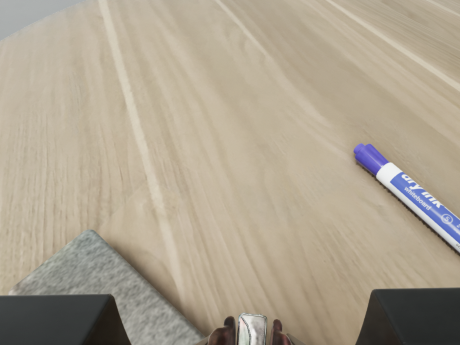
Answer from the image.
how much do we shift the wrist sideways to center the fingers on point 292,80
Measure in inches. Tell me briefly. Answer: About 2.0 in to the right.
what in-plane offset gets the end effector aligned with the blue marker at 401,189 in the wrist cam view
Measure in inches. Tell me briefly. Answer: It needs 4.5 in to the right and 0.4 in up.
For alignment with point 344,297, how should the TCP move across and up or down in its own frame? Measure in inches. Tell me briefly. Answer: Move 2.3 in to the right and 1.2 in down.
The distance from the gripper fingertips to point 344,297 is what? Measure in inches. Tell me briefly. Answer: 3.4 in away.
